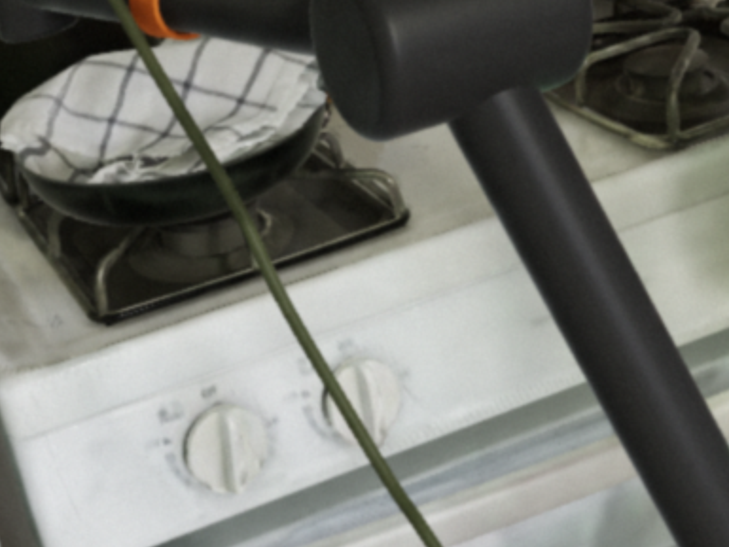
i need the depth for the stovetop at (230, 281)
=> about 0.895 meters
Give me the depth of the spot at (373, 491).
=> about 0.917 meters
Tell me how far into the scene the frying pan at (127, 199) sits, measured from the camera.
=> about 0.858 meters
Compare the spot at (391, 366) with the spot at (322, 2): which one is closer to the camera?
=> the spot at (322, 2)
